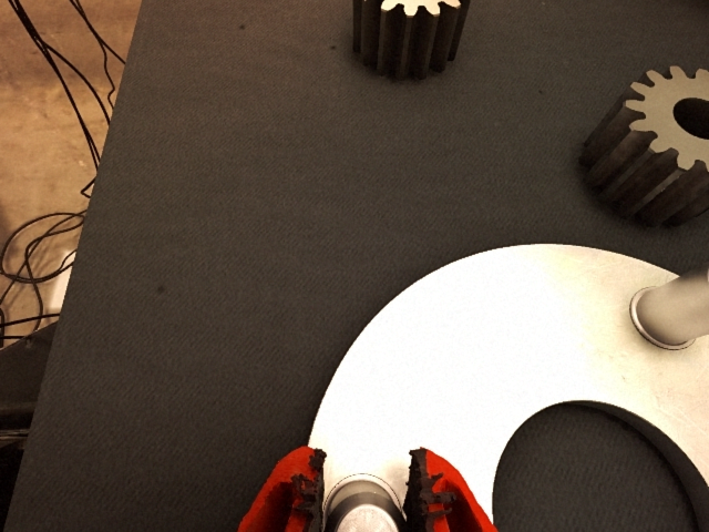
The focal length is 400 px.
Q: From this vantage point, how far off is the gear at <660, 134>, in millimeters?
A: Around 111 millimeters
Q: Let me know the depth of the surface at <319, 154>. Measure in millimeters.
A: Around 139 millimeters
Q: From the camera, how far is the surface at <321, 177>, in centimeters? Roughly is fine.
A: Around 13 centimeters
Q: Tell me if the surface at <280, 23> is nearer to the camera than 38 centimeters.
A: Yes
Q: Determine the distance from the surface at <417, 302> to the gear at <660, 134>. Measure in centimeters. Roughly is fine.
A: Around 8 centimeters
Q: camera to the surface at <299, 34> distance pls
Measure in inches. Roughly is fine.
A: Around 6 inches
